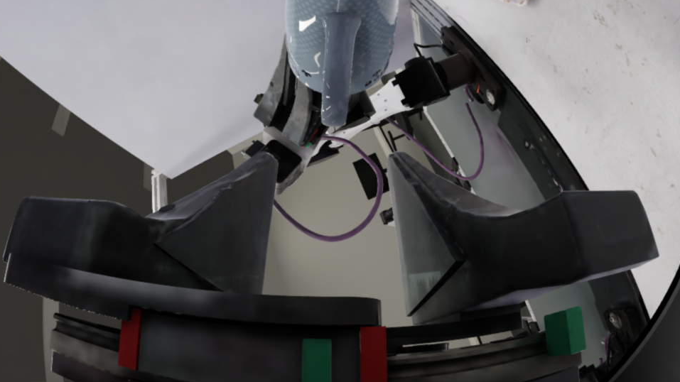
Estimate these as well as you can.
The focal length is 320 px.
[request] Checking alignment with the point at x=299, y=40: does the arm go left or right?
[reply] Left.
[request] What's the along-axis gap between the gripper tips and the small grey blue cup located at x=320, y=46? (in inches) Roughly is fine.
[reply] Approx. 2 inches.
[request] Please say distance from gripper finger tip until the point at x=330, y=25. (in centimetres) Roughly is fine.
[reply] Approx. 6 centimetres.
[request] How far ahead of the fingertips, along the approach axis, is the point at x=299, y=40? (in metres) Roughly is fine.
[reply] Approx. 0.06 metres.
